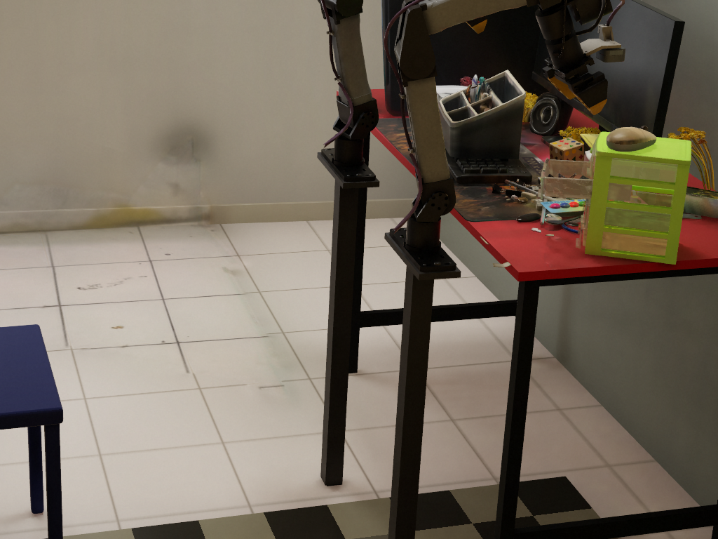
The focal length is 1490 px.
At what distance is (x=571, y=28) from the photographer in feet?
8.57

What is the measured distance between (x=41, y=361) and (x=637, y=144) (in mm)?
1251

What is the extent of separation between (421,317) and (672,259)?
48.1 centimetres

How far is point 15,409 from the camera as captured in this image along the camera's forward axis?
110.50 inches

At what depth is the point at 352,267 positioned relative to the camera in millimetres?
3282

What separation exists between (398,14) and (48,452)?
3.507 feet

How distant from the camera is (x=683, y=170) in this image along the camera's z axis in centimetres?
270.8

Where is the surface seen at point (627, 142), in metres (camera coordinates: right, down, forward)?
(0.491, -0.231, 2.715)

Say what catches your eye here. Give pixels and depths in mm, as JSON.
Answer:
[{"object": "lime green drawer cabinet", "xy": [653, 168], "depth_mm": 2732}, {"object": "desk organizer", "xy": [459, 122], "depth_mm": 3180}, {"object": "magnet button card", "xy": [558, 207], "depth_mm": 2988}, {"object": "chair", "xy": [27, 357], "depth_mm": 3013}]

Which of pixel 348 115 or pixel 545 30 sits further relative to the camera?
pixel 348 115

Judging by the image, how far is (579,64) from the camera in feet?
8.60

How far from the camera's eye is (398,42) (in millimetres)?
2643

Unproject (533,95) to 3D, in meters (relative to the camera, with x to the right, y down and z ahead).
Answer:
(0.420, -0.416, 3.571)

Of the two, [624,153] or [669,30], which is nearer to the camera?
[624,153]

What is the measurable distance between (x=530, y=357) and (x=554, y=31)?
633 mm

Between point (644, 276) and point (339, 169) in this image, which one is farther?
point (339, 169)

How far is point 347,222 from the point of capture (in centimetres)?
323.8

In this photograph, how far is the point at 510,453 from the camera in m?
2.92
